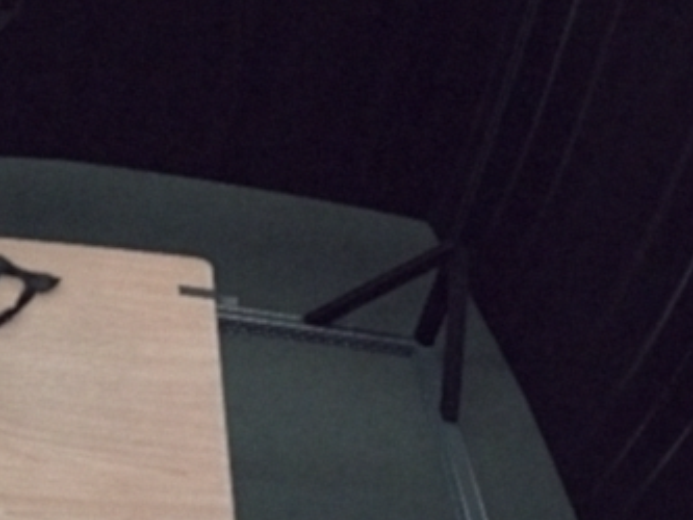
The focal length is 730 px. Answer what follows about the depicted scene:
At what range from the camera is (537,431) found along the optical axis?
186.0 cm

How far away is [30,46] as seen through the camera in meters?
2.334

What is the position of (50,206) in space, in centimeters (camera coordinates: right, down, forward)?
(-94.1, -19.1, 221.7)

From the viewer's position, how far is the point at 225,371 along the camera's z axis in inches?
67.61

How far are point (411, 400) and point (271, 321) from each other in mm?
410

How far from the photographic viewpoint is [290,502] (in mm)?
1402

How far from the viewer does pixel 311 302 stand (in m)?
2.103

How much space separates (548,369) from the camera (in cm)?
188.9

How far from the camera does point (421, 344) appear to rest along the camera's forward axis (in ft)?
6.446

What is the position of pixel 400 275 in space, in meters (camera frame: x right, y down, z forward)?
(0.137, 0.038, 1.853)

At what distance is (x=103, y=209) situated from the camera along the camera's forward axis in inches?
89.99

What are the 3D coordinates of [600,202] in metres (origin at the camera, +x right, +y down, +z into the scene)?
(0.657, -0.162, 1.823)

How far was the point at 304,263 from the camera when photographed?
7.558 feet
